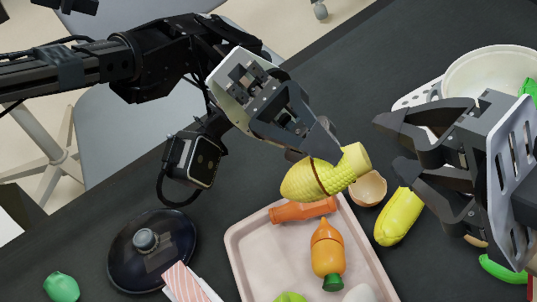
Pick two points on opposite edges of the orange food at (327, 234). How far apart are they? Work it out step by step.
True span ≈ 2.9 cm
Edge pixels: (313, 234), (340, 234)
Apparent span = 340 - 313 = 27 px
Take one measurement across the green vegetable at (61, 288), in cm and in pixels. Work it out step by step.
True span ≈ 3.5 cm
Edge pixels: (51, 299), (72, 278)
Apparent span = √((72 - 51)² + (299 - 278)²) = 30 px
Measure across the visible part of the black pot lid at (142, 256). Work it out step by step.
True span ≈ 11.9 cm
Edge pixels: (112, 283), (189, 217)
Apparent span = √((189 - 112)² + (283 - 217)²) = 101 px
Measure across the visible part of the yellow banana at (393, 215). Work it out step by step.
True span ≈ 3.4 cm
Edge pixels: (383, 208), (410, 228)
Apparent span = √((410 - 383)² + (228 - 208)²) = 34 px
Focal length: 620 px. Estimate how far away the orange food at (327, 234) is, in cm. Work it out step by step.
Depth = focal length · true span / apparent span = 620 · 2.9 / 27 = 66.6 cm
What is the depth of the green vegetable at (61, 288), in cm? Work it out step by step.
Depth = focal length · true span / apparent span = 620 · 3.5 / 30 = 72.3 cm
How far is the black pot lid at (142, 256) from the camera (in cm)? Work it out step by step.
Depth = focal length · true span / apparent span = 620 · 11.9 / 101 = 73.0 cm
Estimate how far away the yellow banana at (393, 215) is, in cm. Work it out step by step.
Depth = focal length · true span / apparent span = 620 · 3.4 / 34 = 62.0 cm
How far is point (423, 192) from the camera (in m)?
0.477
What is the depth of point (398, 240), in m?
0.640
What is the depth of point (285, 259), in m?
0.689
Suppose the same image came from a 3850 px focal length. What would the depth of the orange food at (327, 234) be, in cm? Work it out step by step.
Depth = focal length · true span / apparent span = 3850 · 2.9 / 27 = 413.5 cm
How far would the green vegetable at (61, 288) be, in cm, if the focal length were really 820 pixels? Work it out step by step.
Depth = focal length · true span / apparent span = 820 · 3.5 / 30 = 95.7 cm
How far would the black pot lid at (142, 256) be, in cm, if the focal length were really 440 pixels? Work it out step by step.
Depth = focal length · true span / apparent span = 440 · 11.9 / 101 = 51.8 cm
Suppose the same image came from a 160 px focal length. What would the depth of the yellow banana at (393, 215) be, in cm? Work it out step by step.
Depth = focal length · true span / apparent span = 160 · 3.4 / 34 = 16.0 cm
